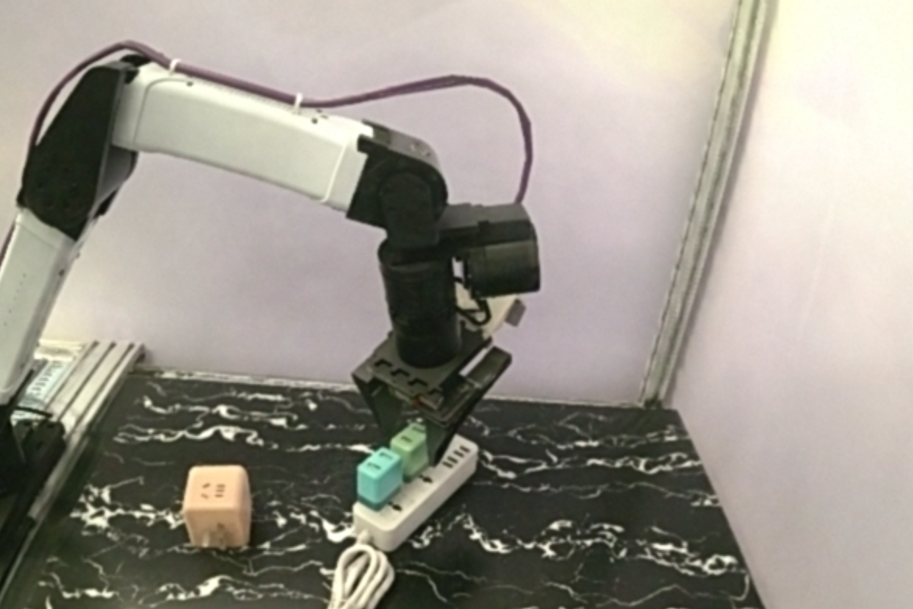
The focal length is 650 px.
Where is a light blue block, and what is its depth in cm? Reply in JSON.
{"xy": [380, 469], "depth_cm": 56.7}
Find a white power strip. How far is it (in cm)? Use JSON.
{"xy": [431, 494], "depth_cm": 61.6}
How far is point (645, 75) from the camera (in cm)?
67.3
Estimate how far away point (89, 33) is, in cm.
57.0
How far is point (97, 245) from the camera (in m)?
0.723
